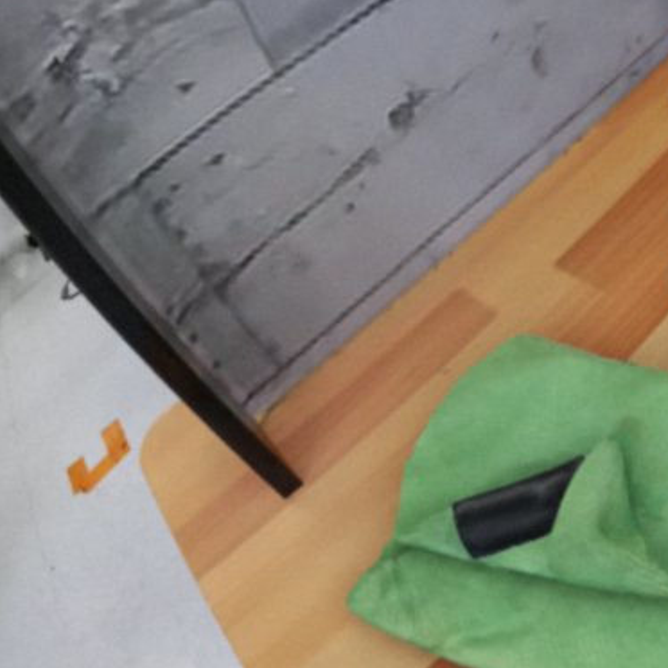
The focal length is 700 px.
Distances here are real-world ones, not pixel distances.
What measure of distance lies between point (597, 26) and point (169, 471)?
0.299m

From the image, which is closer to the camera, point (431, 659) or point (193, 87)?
point (431, 659)

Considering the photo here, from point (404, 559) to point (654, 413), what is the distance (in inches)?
3.57

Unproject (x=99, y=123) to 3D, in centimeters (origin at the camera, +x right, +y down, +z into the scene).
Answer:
(-8.3, -7.1, 22.8)

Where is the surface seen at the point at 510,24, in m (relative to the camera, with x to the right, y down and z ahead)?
(0.079, -0.139, 0.286)

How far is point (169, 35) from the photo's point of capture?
0.741ft

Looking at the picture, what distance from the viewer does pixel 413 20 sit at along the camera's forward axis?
26.5cm

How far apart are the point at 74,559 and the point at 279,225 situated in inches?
43.47

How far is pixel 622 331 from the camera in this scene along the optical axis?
24.4cm

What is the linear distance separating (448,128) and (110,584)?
1044 millimetres

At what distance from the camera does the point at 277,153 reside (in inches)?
10.40

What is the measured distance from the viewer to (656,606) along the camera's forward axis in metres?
0.168

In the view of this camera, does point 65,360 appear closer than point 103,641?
No

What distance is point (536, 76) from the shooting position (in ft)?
0.997

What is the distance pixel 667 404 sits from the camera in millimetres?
191

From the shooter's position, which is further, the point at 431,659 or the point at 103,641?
the point at 103,641

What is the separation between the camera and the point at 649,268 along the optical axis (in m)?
0.255
